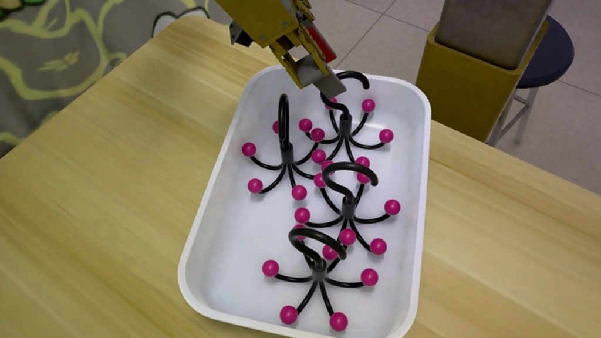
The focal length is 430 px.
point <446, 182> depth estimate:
22.8 inches
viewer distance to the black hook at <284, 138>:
19.0 inches
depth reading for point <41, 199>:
23.2 inches
